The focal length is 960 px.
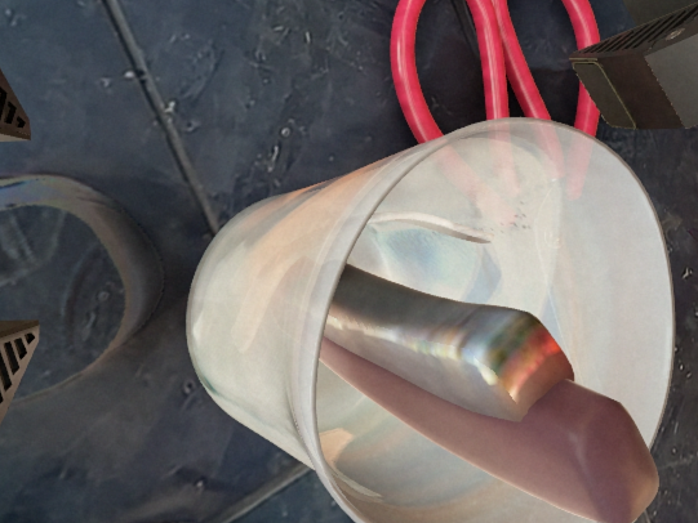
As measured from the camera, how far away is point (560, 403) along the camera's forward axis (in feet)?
0.73

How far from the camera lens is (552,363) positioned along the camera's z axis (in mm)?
229

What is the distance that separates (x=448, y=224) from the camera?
289 mm

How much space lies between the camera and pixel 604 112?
31.2 centimetres

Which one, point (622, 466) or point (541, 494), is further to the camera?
point (541, 494)

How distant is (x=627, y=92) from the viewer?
29.0cm

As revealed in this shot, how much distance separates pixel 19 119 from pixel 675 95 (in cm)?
17.5

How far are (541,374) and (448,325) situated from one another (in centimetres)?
2.7

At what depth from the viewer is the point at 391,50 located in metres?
0.35

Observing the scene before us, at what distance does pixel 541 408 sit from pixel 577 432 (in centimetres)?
1.1

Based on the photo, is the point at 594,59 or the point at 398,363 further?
the point at 594,59

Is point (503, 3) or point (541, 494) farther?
point (503, 3)

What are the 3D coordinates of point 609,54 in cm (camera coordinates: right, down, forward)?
(7.7, -6.1, 28.7)

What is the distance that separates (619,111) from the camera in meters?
0.30

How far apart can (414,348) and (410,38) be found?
140mm

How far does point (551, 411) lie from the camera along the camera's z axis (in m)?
0.22

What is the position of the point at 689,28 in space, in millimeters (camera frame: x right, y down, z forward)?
(92, -63, 263)

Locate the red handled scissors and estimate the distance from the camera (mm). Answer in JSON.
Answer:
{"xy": [493, 13], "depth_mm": 365}
